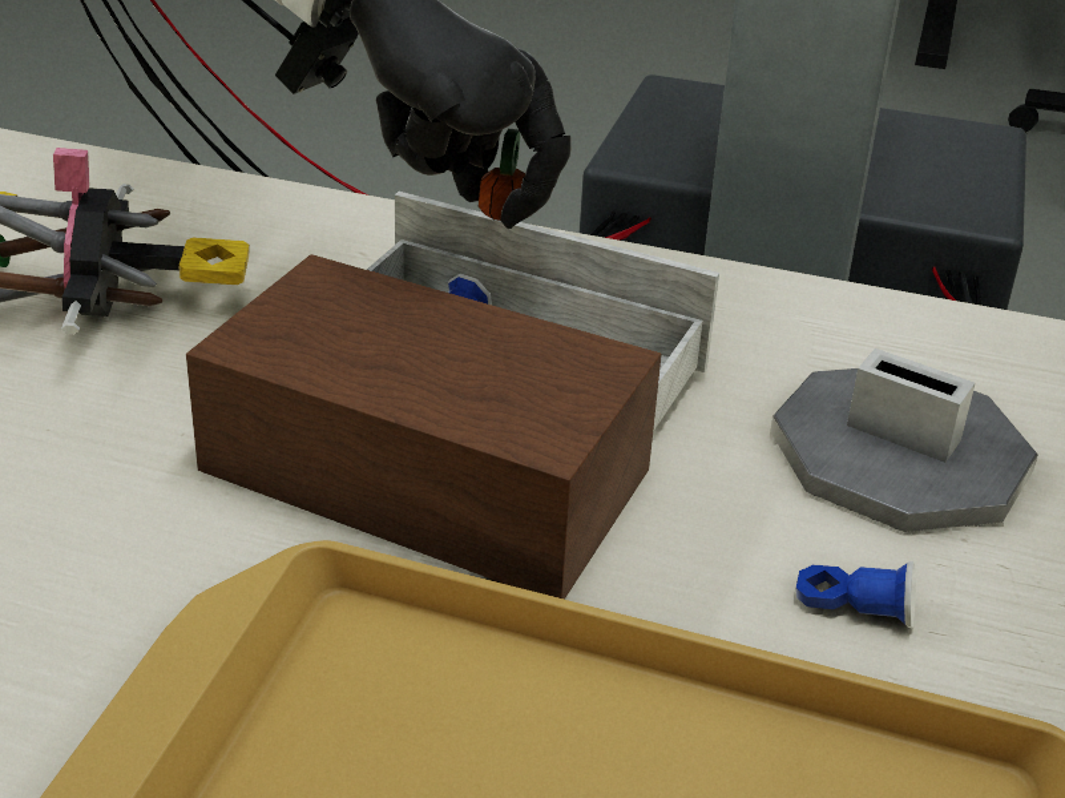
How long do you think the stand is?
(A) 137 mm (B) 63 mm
(A)
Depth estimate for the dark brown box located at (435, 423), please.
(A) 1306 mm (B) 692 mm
(B)
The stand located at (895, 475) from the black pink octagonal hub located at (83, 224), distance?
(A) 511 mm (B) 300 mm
(A)
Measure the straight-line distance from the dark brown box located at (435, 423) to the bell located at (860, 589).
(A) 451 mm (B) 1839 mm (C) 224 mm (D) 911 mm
(C)
